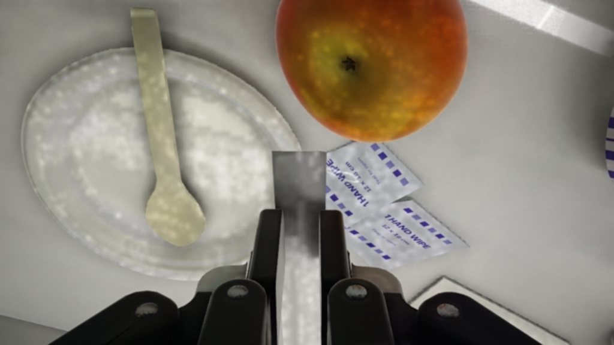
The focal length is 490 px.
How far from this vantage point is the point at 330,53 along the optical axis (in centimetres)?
17.9

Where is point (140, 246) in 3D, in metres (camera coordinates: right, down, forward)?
(-0.102, 0.046, 0.302)

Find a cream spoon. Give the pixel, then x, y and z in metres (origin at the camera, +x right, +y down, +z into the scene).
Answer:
(177,211), at (-0.077, 0.023, 0.290)

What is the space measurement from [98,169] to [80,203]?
25 mm

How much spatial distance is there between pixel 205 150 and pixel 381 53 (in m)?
0.131

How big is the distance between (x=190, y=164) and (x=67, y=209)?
0.076 m

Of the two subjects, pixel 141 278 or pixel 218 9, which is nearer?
pixel 218 9

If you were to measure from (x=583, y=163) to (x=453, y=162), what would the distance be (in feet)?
0.226

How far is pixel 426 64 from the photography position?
0.167 meters

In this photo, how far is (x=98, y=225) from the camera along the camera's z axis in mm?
292

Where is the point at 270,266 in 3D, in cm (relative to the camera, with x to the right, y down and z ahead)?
(-0.9, 2.3, 11.9)

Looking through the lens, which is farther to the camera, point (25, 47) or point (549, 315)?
point (549, 315)

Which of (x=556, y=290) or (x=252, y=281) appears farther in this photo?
(x=556, y=290)

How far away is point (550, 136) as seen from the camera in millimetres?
254

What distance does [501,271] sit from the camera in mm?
314

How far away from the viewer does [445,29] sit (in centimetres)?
16.9

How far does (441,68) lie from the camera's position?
0.561 feet

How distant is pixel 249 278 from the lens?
115mm

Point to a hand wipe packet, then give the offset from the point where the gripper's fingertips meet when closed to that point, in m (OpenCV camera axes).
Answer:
(407, 235), offset (0.062, 0.018, 0.144)
